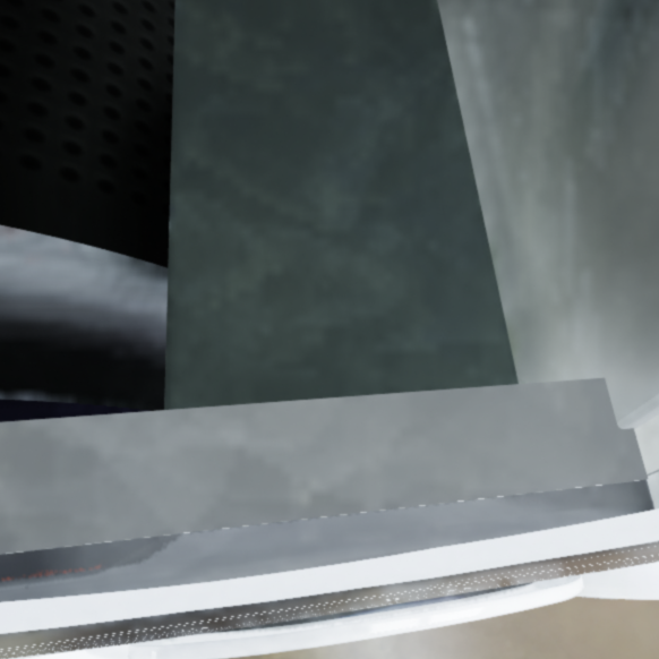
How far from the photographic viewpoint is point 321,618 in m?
0.121

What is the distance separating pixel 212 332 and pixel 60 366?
6.22 inches

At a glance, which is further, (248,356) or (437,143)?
(437,143)

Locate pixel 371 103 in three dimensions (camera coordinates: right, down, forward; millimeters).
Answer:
(22, -95, 206)

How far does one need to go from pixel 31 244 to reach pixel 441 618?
8.84 inches

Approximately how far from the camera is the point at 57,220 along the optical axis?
22.4 cm

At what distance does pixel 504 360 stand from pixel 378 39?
6.46 inches

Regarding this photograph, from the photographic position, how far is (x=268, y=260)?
0.171m

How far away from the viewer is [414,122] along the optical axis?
0.202m

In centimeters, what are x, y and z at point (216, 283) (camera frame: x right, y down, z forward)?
(-3.8, -1.4, 16.7)

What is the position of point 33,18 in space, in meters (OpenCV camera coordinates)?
(-0.142, -0.149, 0.265)

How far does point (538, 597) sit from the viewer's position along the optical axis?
0.369 feet

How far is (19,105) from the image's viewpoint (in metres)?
0.240

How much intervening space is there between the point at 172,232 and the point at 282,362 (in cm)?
6.5

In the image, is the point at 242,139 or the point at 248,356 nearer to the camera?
the point at 248,356

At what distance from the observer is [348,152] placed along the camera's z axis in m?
0.194

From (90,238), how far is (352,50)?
0.488ft

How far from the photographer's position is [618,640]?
789mm

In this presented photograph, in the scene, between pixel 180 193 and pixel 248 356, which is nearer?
pixel 248 356

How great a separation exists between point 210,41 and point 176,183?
0.076 meters

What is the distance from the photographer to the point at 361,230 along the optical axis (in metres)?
0.178
